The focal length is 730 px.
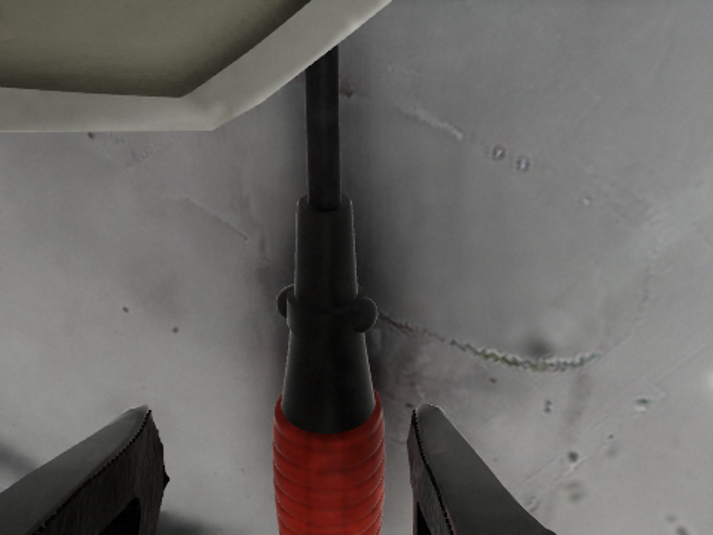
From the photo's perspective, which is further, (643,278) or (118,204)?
(118,204)

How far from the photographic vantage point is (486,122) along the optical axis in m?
0.096

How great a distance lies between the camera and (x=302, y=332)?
103mm

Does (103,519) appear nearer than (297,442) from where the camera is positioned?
Yes

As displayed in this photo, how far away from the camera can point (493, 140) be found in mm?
97

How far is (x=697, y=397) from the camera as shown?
0.104 meters

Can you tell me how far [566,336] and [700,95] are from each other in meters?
0.038

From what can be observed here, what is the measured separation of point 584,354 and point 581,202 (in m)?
0.024

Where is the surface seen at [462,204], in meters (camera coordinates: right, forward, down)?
(0.015, 0.102, -0.009)

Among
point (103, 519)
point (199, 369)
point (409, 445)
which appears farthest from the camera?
point (199, 369)

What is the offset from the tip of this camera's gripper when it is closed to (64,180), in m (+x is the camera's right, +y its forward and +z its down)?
(-0.039, 0.014, -0.041)

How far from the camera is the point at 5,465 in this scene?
6.62 inches

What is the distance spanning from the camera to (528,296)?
0.105m

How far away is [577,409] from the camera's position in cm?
11.1

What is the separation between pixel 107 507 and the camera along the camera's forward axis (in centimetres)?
8.7

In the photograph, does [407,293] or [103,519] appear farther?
[407,293]

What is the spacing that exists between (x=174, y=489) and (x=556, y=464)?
0.261ft

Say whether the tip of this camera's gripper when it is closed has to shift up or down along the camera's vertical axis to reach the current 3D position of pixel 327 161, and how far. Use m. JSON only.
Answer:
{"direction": "up", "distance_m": 0.040}

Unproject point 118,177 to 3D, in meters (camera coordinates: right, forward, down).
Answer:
(-0.039, 0.120, -0.015)

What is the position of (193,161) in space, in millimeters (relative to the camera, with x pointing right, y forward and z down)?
(-25, 114, -17)

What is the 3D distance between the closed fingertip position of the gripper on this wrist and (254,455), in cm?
3.2

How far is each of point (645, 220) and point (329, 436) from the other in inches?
2.12

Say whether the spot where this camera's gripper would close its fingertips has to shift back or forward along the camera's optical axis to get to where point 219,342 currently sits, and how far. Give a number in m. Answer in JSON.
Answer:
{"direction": "forward", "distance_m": 0.019}

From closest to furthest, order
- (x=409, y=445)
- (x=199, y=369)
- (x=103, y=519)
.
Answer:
(x=103, y=519)
(x=409, y=445)
(x=199, y=369)

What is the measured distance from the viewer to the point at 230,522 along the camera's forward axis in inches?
5.93

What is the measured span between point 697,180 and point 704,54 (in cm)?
1.5

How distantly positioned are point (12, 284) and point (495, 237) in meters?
0.094
